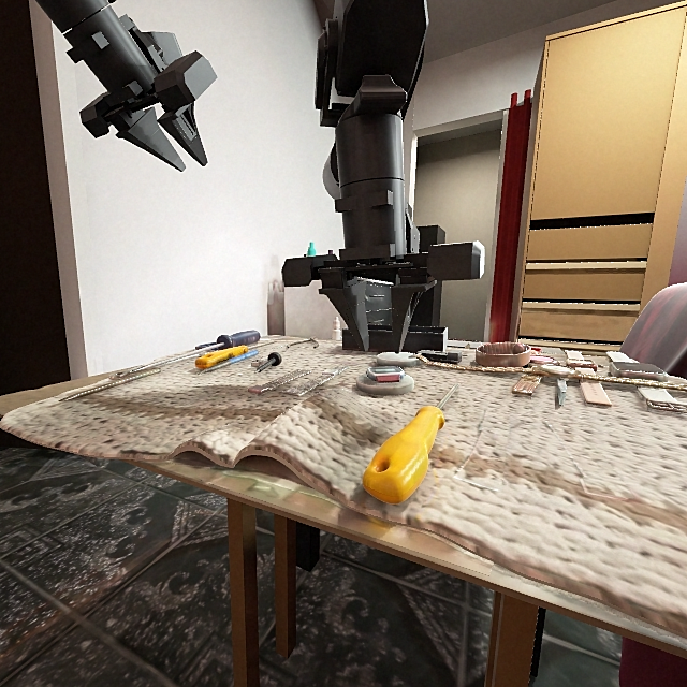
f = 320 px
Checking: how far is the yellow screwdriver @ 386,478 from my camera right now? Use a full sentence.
Seen from the camera, the yellow screwdriver @ 386,478 lies at a depth of 139 millimeters.
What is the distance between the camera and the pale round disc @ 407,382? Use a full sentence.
The pale round disc @ 407,382 is at a depth of 300 millimeters.
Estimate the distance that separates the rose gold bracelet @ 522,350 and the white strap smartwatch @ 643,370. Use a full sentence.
The real-world distance between the rose gold bracelet @ 522,350 and the white strap smartwatch @ 643,370 is approximately 108 millimeters.
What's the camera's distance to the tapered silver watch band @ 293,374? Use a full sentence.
The range from the camera to the tapered silver watch band @ 293,374 is 359 millimeters.
